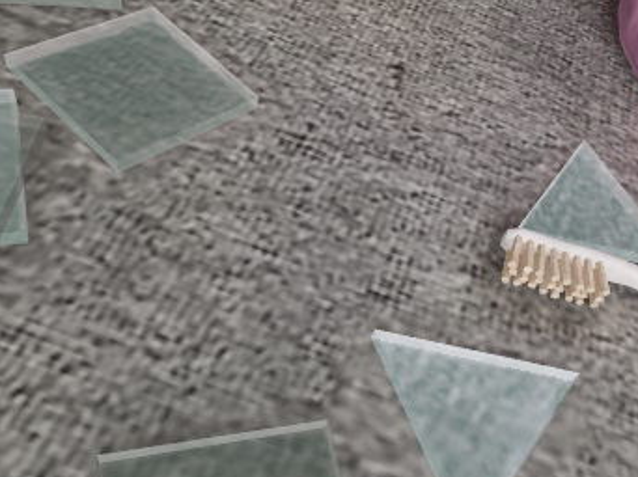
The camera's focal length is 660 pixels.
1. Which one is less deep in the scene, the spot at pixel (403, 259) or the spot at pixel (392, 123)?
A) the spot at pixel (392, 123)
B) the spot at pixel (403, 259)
B
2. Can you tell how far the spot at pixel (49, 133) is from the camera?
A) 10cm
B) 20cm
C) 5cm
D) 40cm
B
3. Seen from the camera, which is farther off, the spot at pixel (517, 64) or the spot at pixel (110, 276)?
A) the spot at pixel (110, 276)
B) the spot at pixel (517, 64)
B
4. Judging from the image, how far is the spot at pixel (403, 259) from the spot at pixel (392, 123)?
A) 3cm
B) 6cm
B
